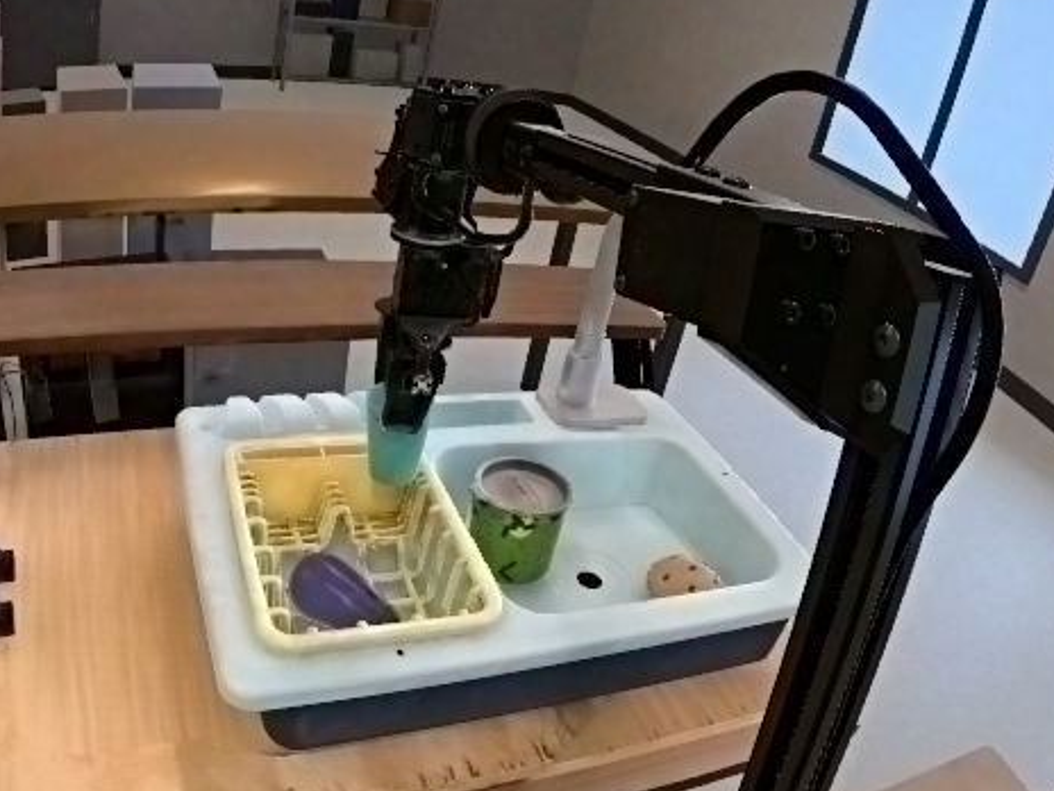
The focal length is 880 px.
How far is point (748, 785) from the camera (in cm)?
24.9
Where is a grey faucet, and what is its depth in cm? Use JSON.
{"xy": [578, 396], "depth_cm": 65.4}
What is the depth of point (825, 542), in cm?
21.5
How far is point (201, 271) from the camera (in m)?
0.727
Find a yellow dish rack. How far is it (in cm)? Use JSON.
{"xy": [344, 487], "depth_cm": 56.1}
